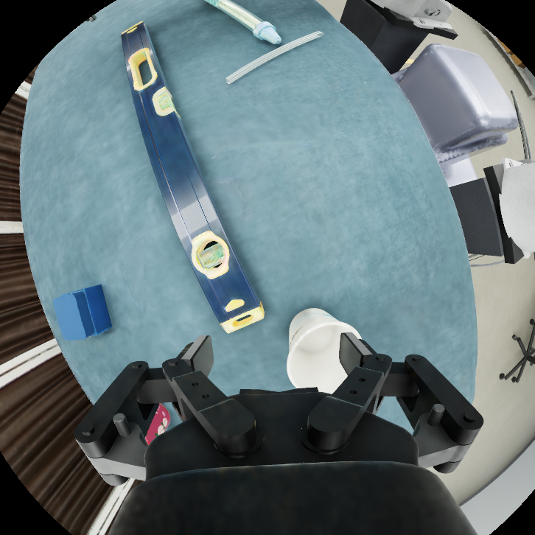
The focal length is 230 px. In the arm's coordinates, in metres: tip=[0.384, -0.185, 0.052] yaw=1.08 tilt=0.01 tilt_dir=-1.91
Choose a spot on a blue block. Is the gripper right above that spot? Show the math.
Blue block: pixel (85, 308)
Where the gripper would land: (274, 305)
Error right in the picture ≈ -0.237 m
Error up in the picture ≈ 0.005 m
Picture right, in the arm's axes = (cos(yaw), sin(yaw)) = (cos(1.08), sin(1.08)) = (0.471, 0.882)
Picture up, in the arm's axes = (-sin(yaw), cos(yaw)) = (-0.882, 0.471)
Move = error right · picture right + error up · picture up = -0.237 · (0.471, 0.882) + 0.005 · (-0.882, 0.471) = (-0.116, -0.207) m
New position = tip + move = (0.384, -0.185) + (-0.116, -0.207) = (0.268, -0.392) m
Length of the move = √((-0.116)² + (-0.207)²) = 0.237 m
Lined up (within 0.02 m)? 0.237 ≥ 0.02, so no
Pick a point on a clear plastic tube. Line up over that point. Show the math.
Clear plastic tube: pixel (264, 57)
Where the gripper would land: (274, 305)
Error right in the picture ≈ -0.011 m
Error up in the picture ≈ 0.333 m
Picture right, in the arm's axes = (cos(yaw), sin(yaw)) = (cos(1.08), sin(1.08)) = (0.471, 0.882)
Picture up, in the arm's axes = (-sin(yaw), cos(yaw)) = (-0.882, 0.471)
Move = error right · picture right + error up · picture up = -0.011 · (0.471, 0.882) + 0.333 · (-0.882, 0.471) = (-0.299, 0.147) m
New position = tip + move = (0.384, -0.185) + (-0.299, 0.147) = (0.085, -0.038) m
Length of the move = √((-0.299)² + 0.147²) = 0.333 m
Lined up to begin with (within 0.02 m)? 0.333 ≥ 0.02, so no
